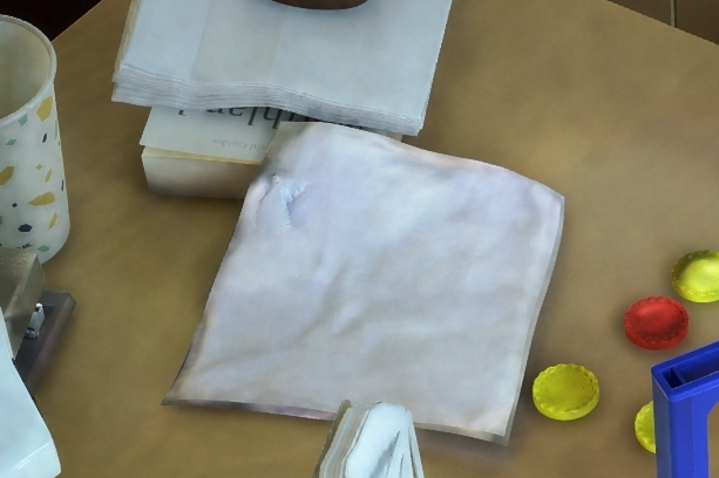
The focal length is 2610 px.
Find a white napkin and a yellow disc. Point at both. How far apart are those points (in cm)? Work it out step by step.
White napkin: at (326, 279), depth: about 128.4 cm
Yellow disc: at (567, 402), depth: about 122.1 cm
Difference in the image plane: about 13.0 cm
Depth difference = 128.4 - 122.1 = 6.3 cm
Straight-line distance = sqrt(difference in the image plane^2 + depth difference^2) = sqrt(13.0^2 + 6.3^2) = 14.4 cm
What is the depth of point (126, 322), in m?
1.291
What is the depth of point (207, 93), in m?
1.337
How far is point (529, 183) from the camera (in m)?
1.318
